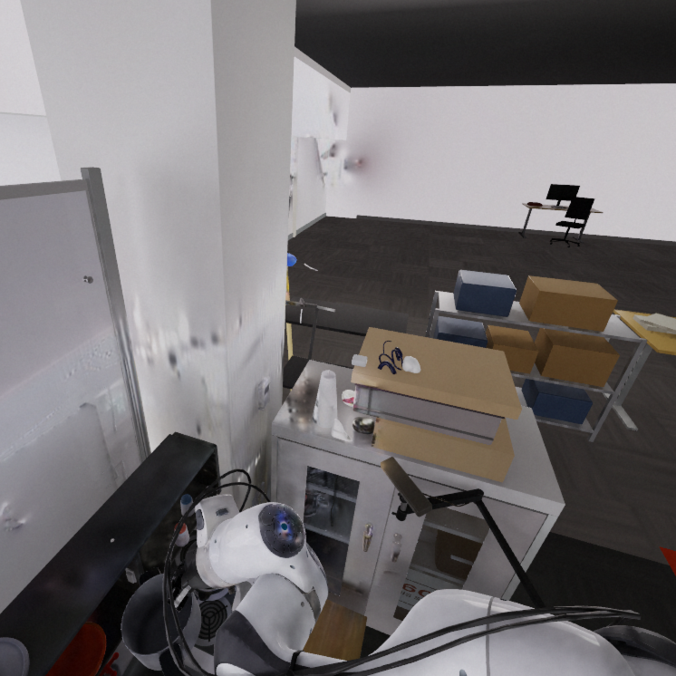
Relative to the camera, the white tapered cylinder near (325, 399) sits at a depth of 49.3 inches.
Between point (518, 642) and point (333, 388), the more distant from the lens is point (333, 388).
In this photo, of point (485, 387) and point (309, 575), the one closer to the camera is point (309, 575).
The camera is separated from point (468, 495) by 45.4 inches.
